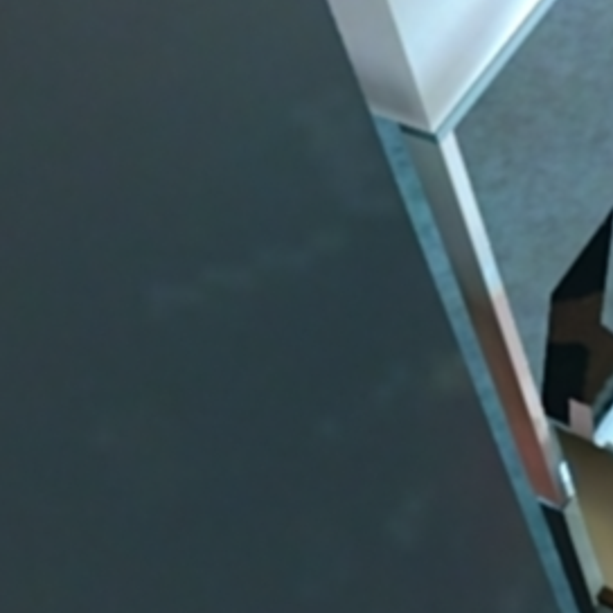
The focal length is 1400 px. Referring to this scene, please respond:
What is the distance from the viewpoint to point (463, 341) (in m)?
4.138

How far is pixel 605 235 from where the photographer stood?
7.434 feet

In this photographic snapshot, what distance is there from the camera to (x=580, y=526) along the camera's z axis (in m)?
2.519

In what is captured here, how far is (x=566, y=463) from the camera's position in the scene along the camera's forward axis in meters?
2.356
